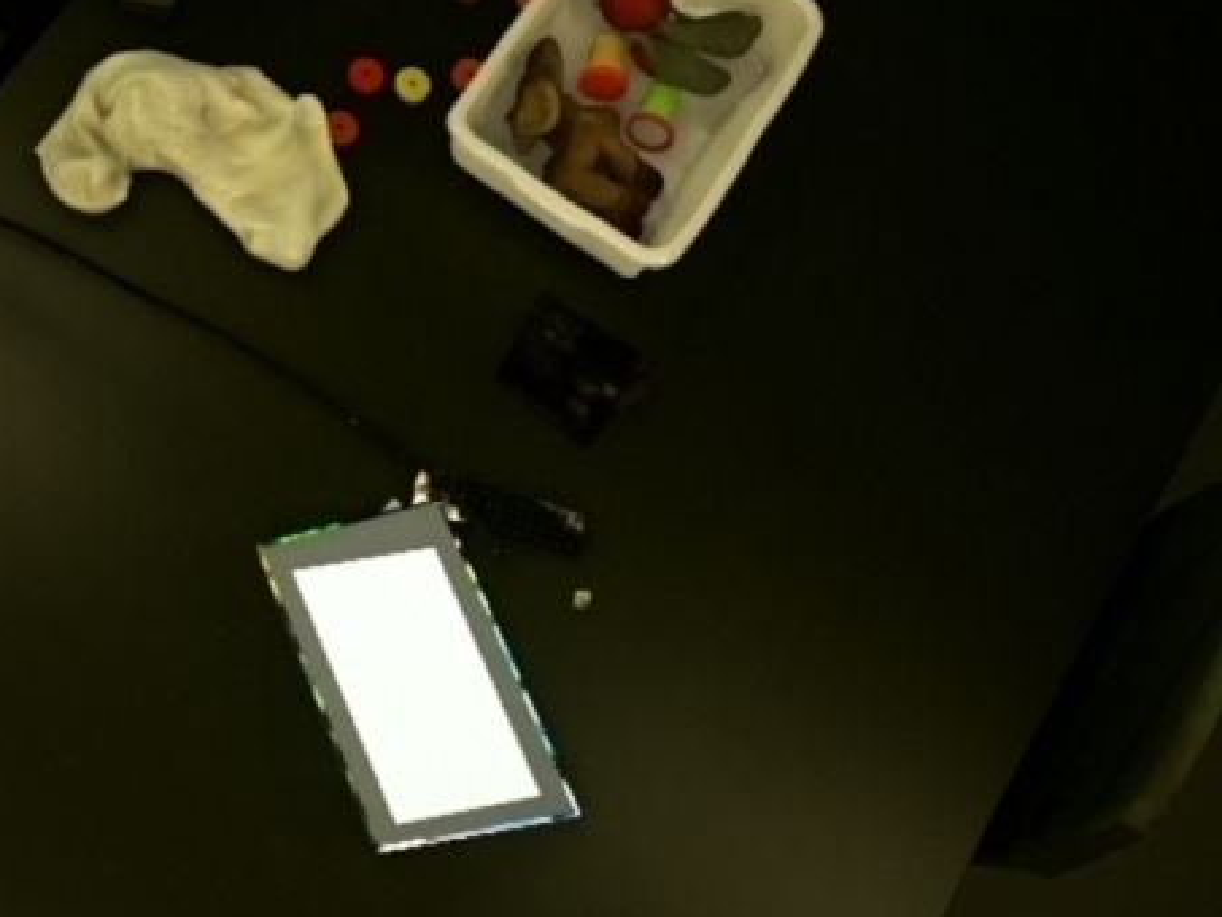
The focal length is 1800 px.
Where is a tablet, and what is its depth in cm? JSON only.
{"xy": [381, 643], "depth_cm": 161.2}
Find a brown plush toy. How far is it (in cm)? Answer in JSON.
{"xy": [624, 195], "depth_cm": 180.4}
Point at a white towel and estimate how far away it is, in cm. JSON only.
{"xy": [179, 125], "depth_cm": 173.1}
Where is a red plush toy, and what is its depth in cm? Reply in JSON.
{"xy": [632, 9], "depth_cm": 183.7}
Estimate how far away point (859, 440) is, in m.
1.825
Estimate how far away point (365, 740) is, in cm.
157.1
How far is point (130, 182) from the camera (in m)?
1.741
